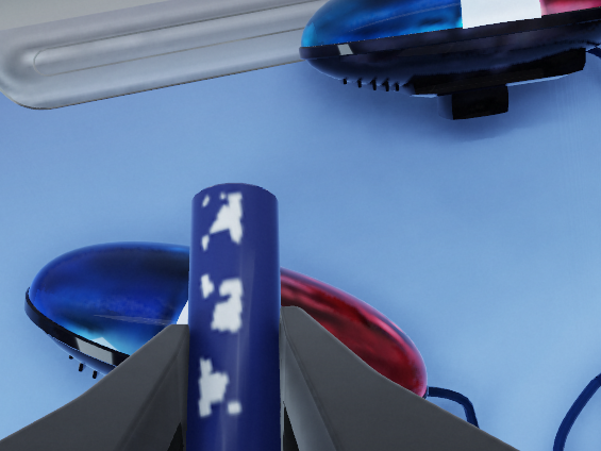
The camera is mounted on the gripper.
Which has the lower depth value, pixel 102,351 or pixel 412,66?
pixel 102,351
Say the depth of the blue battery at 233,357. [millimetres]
96
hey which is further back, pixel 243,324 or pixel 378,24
pixel 378,24
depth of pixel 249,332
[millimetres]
98
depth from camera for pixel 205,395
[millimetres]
94
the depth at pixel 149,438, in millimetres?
67
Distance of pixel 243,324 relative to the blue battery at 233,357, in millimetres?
5
